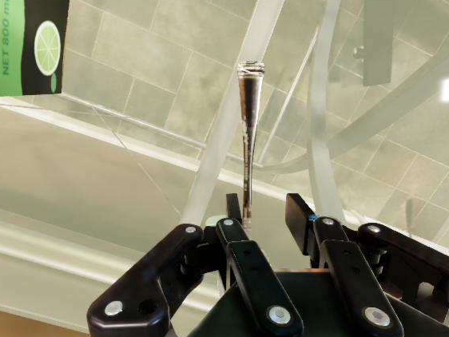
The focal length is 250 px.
- forward distance from the gripper tips along the approach axis to the surface at (248, 190): 1 cm.
- forward distance from the gripper tips along the approach axis to the surface at (55, 55): 1 cm.
- EE-frame delta to the surface at (49, 82): Left 13 cm, up 8 cm, forward 1 cm.
- in-plane offset from the gripper axis to the surface at (55, 55): Left 13 cm, up 9 cm.
